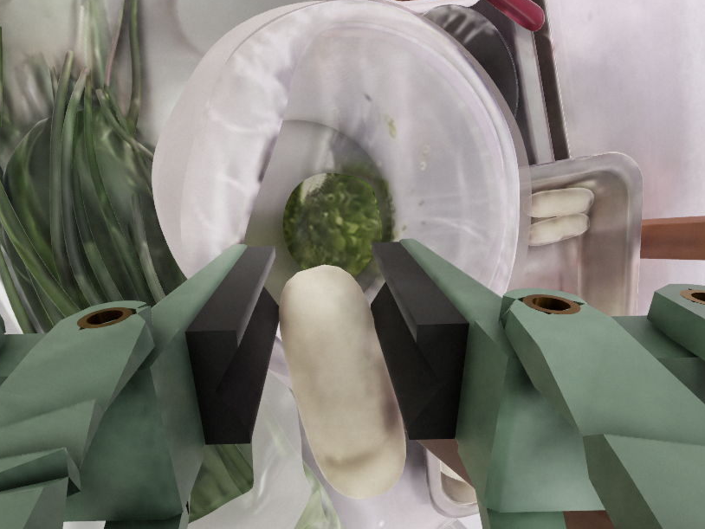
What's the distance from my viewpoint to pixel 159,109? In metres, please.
0.25 metres or so.

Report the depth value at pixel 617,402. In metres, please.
Pixel 617,402 sits about 0.03 metres away.

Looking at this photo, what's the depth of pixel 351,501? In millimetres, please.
The depth is 333 millimetres.

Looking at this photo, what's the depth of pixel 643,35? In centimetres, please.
Roughly 40 centimetres from the viewpoint.

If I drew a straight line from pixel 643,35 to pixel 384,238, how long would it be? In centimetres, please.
Approximately 35 centimetres.

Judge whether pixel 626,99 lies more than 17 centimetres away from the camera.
yes

